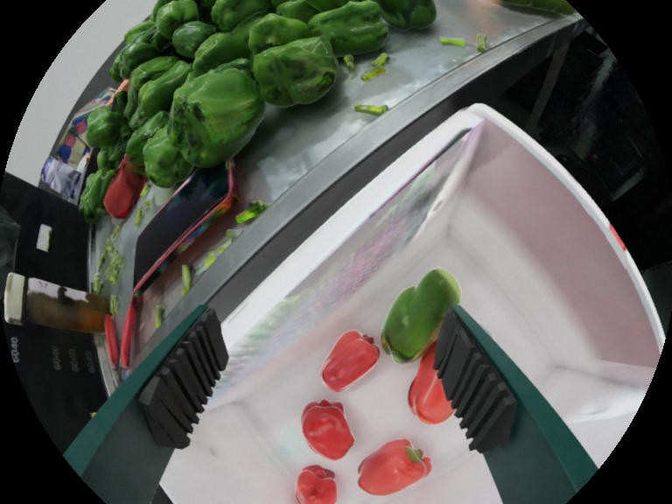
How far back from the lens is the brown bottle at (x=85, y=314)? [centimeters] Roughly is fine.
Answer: 20 centimeters
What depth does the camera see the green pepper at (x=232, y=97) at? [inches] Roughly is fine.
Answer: 6 inches
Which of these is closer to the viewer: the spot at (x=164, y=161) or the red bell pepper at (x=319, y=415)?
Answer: the spot at (x=164, y=161)
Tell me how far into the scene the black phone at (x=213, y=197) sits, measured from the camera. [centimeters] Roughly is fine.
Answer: 17 centimeters
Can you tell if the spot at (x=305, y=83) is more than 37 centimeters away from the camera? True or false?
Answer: false
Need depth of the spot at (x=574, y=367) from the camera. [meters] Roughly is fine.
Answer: 0.18 meters
